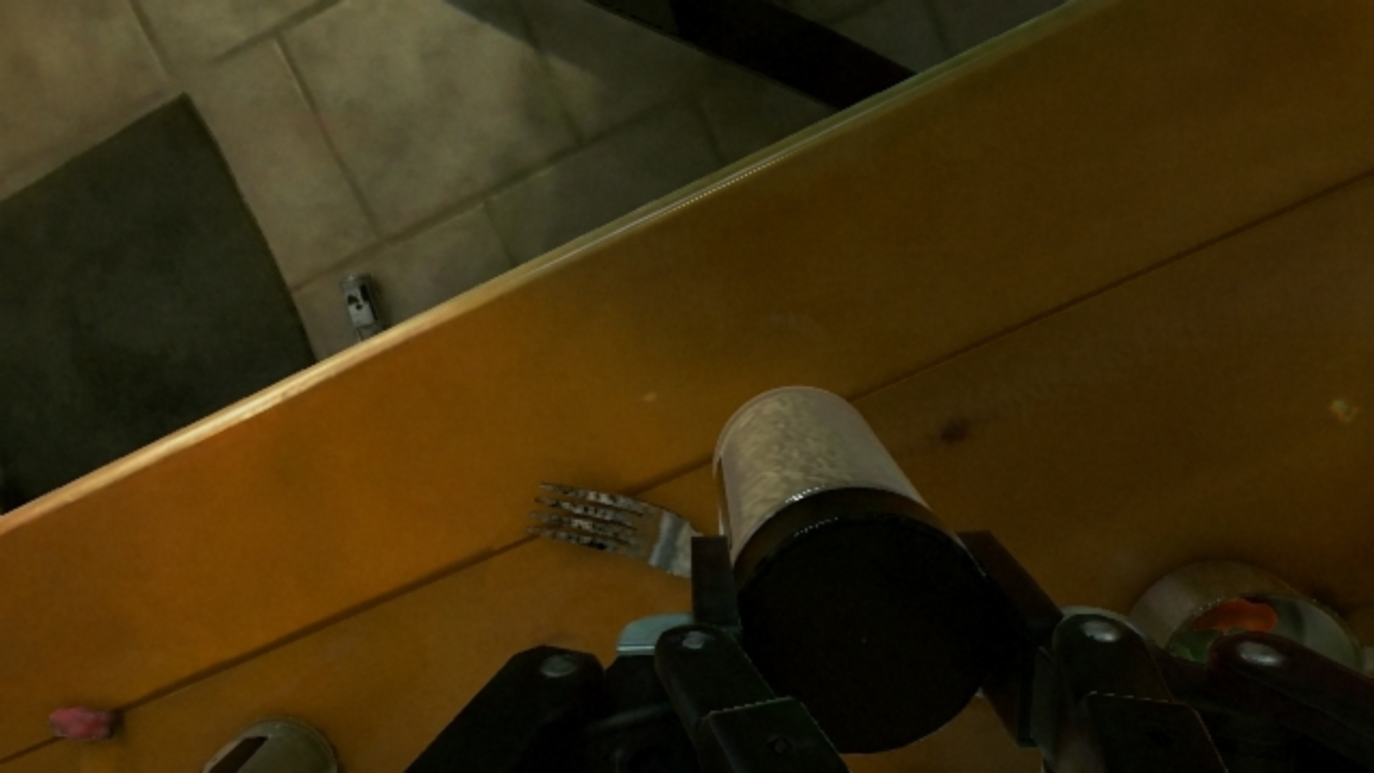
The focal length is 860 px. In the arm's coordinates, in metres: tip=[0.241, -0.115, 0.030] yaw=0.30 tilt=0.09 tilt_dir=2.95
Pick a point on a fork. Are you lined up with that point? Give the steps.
Fork: pixel (670, 544)
Spot straight below the gripper: (815, 484)
Gap right in the image ≈ -0.046 m
Gap up in the image ≈ -0.042 m
Image right, in the arm's axes = (cos(yaw), sin(yaw)) = (cos(0.30), sin(0.30)) = (0.955, 0.296)
Image up, in the arm's axes = (-sin(yaw), cos(yaw)) = (-0.296, 0.955)
Move = gap right × image right + gap up × image up = -0.046 × (0.955, 0.296) + (-0.042) × (-0.296, 0.955) = (-0.031, -0.054) m
Goal = tip + move = (0.241, -0.115) + (-0.031, -0.054) = (0.210, -0.169) m
Distance to move = √((-0.031)² + (-0.054)²) = 0.062 m
Lined up (within 0.02 m)? 0.062 ≥ 0.02, so no
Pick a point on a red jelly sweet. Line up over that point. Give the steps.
Red jelly sweet: pixel (91, 722)
Spot straight below the gripper: (815, 484)
Gap right in the image ≈ -0.270 m
Gap up in the image ≈ -0.115 m
Image right, in the arm's axes = (cos(yaw), sin(yaw)) = (cos(0.30), sin(0.30)) = (0.955, 0.296)
Image up, in the arm's axes = (-sin(yaw), cos(yaw)) = (-0.296, 0.955)
Move = gap right × image right + gap up × image up = -0.270 × (0.955, 0.296) + (-0.115) × (-0.296, 0.955) = (-0.224, -0.190) m
Goal = tip + move = (0.241, -0.115) + (-0.224, -0.190) = (0.017, -0.305) m
Distance to move = √((-0.224)² + (-0.190)²) = 0.294 m
Already lined up (within 0.02 m)? 0.294 ≥ 0.02, so no
